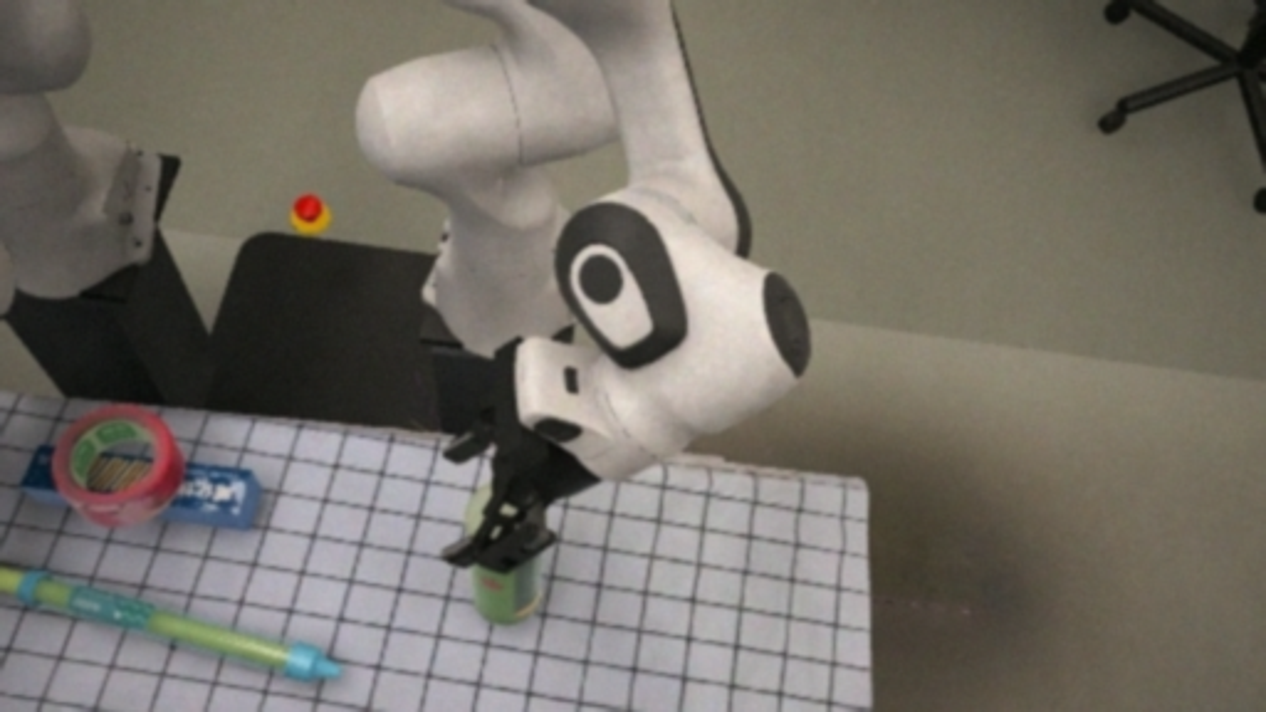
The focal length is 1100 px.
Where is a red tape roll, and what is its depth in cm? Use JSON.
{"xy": [157, 495], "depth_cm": 103.3}
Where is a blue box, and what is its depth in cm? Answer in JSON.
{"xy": [236, 488], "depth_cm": 107.5}
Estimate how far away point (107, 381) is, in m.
1.389
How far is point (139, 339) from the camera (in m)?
1.316
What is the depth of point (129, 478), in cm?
107.0
